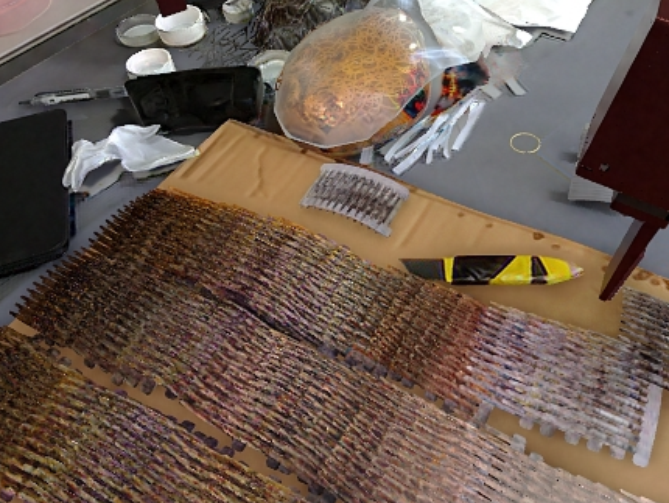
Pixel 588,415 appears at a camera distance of 13.1in.
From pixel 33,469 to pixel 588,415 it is 10.9in.
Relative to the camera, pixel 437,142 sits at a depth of 19.6in.
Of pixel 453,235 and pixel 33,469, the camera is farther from pixel 453,235.
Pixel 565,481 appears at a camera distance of 12.2in.
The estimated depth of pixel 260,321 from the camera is 15.5in.
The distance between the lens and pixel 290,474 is 13.4in.
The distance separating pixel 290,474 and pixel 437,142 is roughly 10.6in.
